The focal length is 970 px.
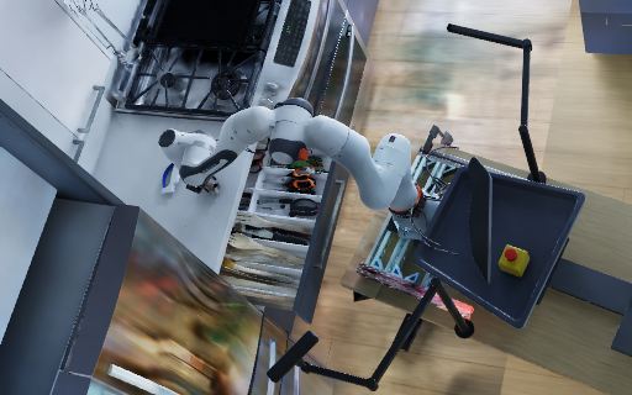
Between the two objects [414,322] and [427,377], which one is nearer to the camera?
[414,322]

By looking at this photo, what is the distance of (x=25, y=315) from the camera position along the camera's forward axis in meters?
2.499

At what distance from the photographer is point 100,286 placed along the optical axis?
2444 millimetres

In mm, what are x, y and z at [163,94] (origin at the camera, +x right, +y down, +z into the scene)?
(-596, -403, 3793)

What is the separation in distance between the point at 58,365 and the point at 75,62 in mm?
1076

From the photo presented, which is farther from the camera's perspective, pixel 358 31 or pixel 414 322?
pixel 358 31

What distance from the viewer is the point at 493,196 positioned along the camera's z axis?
10.146 ft

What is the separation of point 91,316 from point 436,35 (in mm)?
2643

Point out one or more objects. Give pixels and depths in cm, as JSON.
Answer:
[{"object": "utensil", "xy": [237, 283], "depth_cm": 343.3}]

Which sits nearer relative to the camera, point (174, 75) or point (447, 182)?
point (447, 182)

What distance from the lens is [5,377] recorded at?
2.439 meters

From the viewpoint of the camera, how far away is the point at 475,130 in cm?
428.8

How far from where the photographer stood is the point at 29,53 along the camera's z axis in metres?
2.853

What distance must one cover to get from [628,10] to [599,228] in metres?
1.106

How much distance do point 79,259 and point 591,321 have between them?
1579 millimetres

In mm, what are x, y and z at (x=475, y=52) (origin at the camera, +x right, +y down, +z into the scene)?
(734, -666, 4454)

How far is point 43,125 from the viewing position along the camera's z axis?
2949mm

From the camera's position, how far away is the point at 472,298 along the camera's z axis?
295.1 cm
